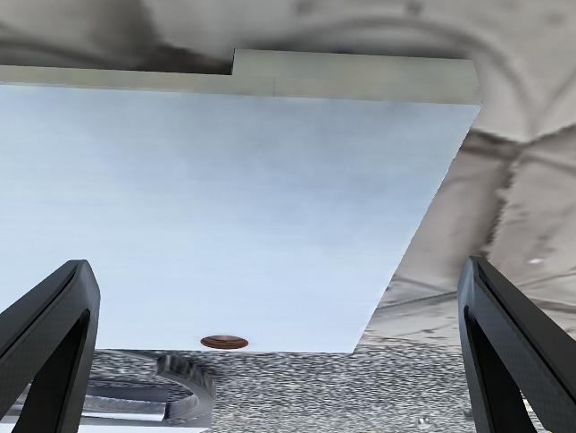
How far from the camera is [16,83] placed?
0.460ft

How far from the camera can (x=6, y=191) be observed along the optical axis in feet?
0.613

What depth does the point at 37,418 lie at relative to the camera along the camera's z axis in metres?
0.113

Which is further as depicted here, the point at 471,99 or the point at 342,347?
the point at 342,347

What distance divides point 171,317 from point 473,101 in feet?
0.716

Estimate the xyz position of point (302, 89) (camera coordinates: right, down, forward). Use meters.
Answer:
(0.004, -0.036, 0.143)

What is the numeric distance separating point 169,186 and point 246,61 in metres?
0.057

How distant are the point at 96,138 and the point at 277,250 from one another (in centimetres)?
9.4

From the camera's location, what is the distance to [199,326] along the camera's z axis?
0.315 m

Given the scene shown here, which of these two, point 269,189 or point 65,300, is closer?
point 65,300

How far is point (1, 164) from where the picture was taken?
0.172 metres

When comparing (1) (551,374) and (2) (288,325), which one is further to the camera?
(2) (288,325)

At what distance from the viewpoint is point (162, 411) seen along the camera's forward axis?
0.532m

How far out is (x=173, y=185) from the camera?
0.182m

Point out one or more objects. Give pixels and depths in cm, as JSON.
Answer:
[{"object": "curved grey strip", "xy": [205, 400], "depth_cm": 49.6}]

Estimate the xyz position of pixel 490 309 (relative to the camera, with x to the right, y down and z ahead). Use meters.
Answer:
(0.041, 0.019, 0.104)

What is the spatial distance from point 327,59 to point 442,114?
0.123 ft

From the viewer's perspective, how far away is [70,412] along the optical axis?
0.381 ft
